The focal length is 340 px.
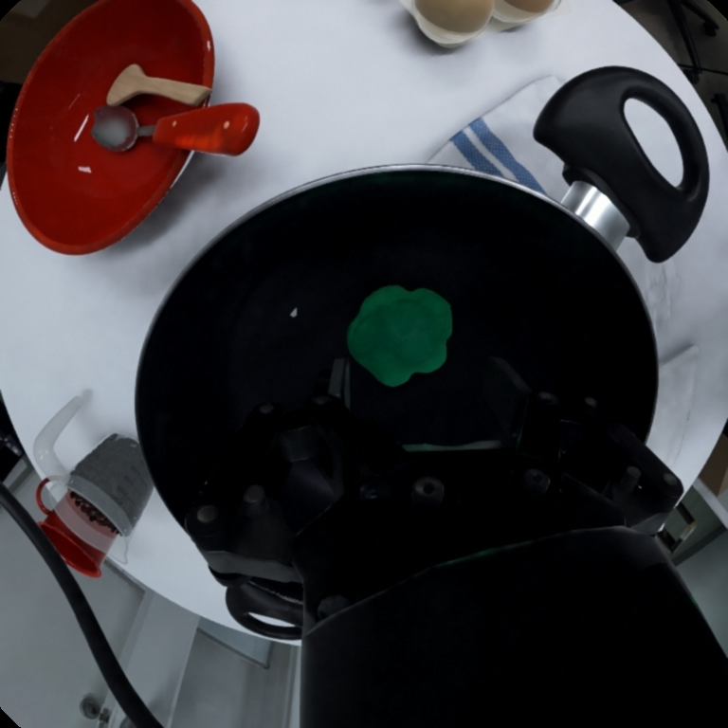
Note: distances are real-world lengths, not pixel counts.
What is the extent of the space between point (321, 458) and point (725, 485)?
182.5 centimetres

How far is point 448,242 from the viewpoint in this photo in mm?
187

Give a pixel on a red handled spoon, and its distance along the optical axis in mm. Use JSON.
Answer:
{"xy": [227, 138], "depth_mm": 93}

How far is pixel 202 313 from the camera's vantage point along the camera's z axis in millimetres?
155

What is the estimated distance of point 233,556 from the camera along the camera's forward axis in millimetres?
67

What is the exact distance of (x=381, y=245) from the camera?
190 mm

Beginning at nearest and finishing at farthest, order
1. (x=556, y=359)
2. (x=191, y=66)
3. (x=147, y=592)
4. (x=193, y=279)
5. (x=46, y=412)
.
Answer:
(x=193, y=279)
(x=191, y=66)
(x=556, y=359)
(x=46, y=412)
(x=147, y=592)

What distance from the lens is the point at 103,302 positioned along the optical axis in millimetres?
205

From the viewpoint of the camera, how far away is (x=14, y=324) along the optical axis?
20.8cm

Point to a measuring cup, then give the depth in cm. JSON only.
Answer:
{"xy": [116, 479], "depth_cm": 20.9}

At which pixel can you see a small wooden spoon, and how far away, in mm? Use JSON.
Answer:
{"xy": [131, 85], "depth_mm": 123}

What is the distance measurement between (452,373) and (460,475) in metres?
0.146

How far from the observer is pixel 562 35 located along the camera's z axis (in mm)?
126

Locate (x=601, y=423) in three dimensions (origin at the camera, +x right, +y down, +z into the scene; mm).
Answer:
(83, 21, 99)

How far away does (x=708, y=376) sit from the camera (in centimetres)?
23.6

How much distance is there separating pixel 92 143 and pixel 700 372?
563mm

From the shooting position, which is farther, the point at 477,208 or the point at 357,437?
the point at 477,208

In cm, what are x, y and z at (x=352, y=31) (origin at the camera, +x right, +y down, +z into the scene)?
(-0.7, -19.6, 13.6)

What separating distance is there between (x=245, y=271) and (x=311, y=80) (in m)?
0.121

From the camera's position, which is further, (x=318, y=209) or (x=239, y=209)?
(x=239, y=209)
